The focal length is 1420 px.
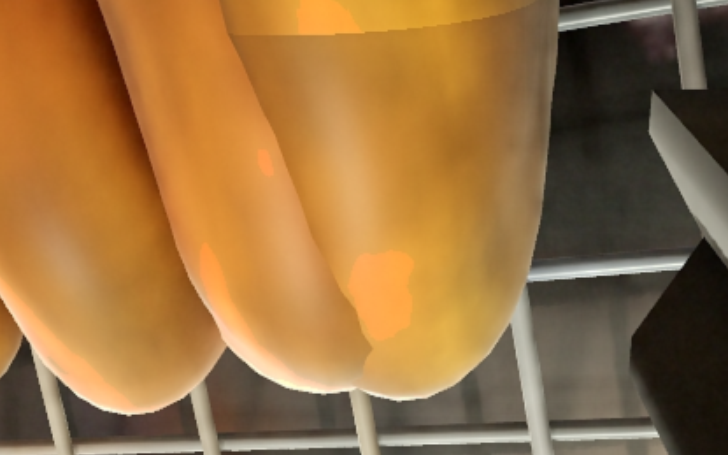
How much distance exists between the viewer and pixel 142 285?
0.483 feet

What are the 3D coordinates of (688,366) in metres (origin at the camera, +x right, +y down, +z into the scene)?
(0.021, 0.009, 0.094)

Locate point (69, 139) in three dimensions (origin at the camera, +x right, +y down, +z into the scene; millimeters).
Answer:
(-29, -9, 139)

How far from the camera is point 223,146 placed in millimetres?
133

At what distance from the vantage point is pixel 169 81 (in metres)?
0.13

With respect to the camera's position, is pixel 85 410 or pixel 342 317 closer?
pixel 342 317

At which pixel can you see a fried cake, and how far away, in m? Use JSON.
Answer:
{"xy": [442, 132], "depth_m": 0.131}

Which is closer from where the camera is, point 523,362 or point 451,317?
point 451,317

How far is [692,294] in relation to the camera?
0.10m

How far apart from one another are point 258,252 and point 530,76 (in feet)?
0.12

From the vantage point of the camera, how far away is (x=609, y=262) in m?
0.21

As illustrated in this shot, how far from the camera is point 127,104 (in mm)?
144

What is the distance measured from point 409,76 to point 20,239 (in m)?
0.04

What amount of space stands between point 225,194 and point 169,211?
0.01 m

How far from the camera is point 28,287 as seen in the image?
0.479ft

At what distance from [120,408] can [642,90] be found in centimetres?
11.4

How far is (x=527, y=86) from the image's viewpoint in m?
0.15

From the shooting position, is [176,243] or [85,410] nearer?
[176,243]
